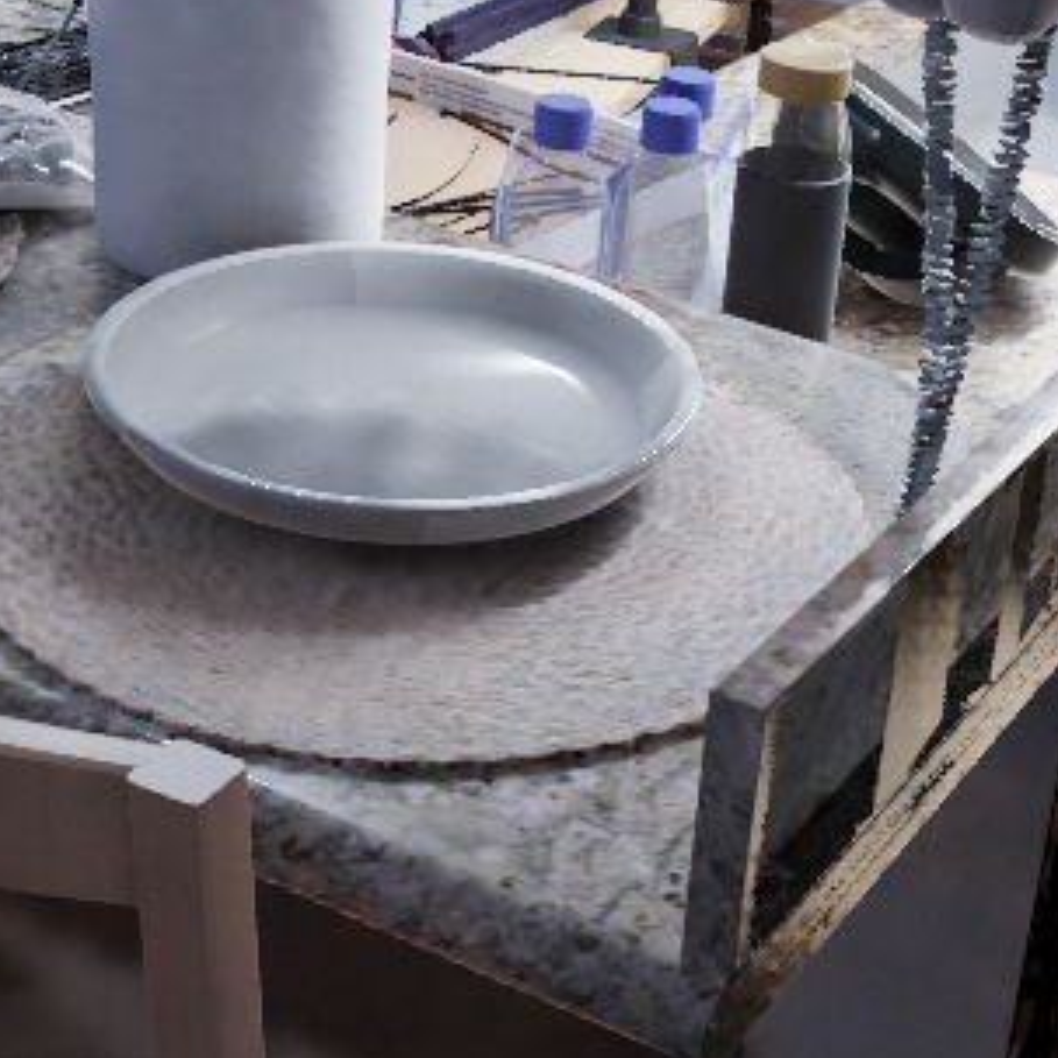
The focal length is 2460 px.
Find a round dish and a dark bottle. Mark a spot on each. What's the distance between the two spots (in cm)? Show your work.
Round dish: at (413, 445), depth ≈ 109.2 cm
Dark bottle: at (790, 183), depth ≈ 133.2 cm
Gap across the image ≈ 21.7 cm
Depth gap = 133.2 − 109.2 = 24.0 cm
Straight-line distance = √(gap across the image² + depth gap²) = √(21.7² + 24.0²) = 32.4 cm
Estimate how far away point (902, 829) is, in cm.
94.7
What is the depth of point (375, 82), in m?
1.240
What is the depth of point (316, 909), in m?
1.289
